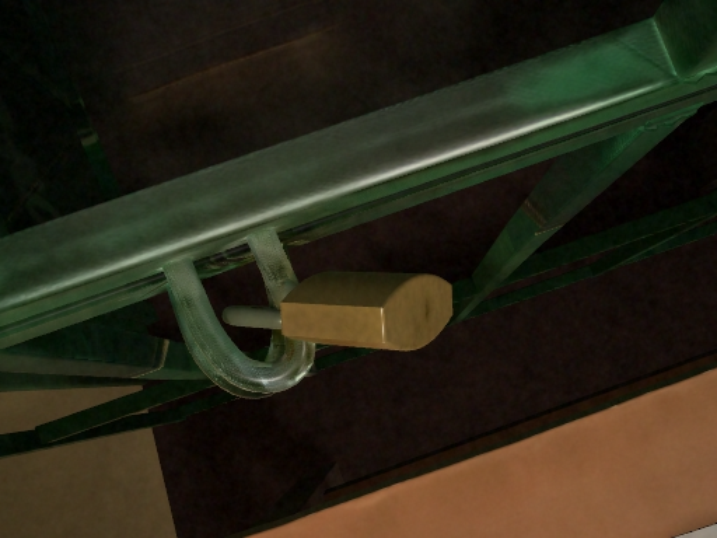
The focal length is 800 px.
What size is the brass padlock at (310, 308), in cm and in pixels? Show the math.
Actual size: about 6.0 cm
Opposite edges: (231, 306), (452, 313)
Size in pixels = sqrt((452 - 231)^2 + (313 - 306)^2) = 221 px
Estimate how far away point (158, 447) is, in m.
1.22
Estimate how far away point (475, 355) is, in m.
1.21
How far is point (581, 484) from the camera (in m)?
0.27
